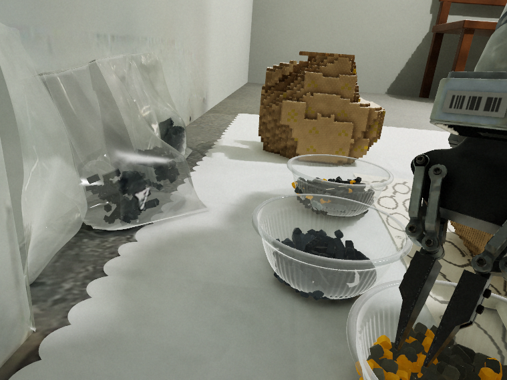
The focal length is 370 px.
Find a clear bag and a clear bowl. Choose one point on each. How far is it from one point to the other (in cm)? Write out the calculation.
Clear bag: at (115, 190), depth ≈ 40.0 cm
Clear bowl: at (369, 240), depth ≈ 39.1 cm
Gap across the image ≈ 27.4 cm
Depth gap = 40.0 - 39.1 = 0.9 cm
Distance = √(gap across the image² + depth gap²) = √(27.4² + 0.9²) = 27.4 cm
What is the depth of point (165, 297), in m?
0.320
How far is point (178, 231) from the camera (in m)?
0.436
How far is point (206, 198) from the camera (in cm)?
53.8
